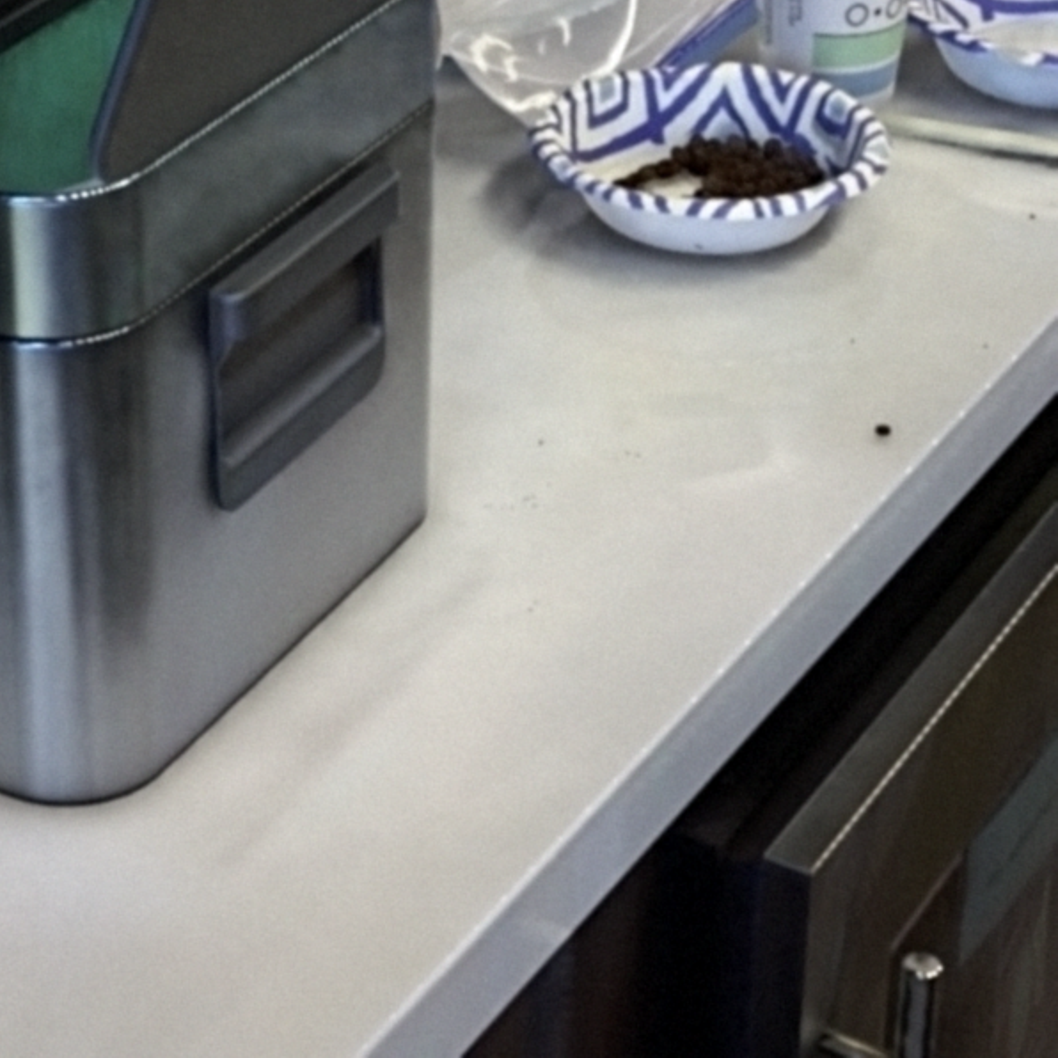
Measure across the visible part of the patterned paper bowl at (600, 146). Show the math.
Actual size ~ 14.7 cm
Edges: (536, 158), (890, 158)
Apparent size = 890 - 536 = 354 px
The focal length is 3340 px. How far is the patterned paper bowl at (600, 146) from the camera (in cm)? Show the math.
Depth = focal length * actual size / apparent size = 3340 * 14.7 / 354 = 138.7 cm
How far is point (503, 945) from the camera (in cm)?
100.7
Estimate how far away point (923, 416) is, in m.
1.265
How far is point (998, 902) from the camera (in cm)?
132.4
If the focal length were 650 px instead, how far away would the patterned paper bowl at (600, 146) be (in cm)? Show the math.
Depth = focal length * actual size / apparent size = 650 * 14.7 / 354 = 27.0 cm
